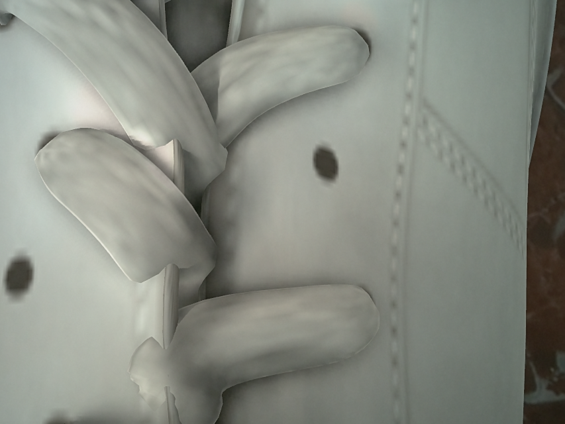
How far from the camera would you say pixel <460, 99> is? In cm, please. 8.2 cm
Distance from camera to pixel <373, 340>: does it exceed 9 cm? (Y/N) N
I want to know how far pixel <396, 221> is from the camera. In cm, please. 7.2 cm
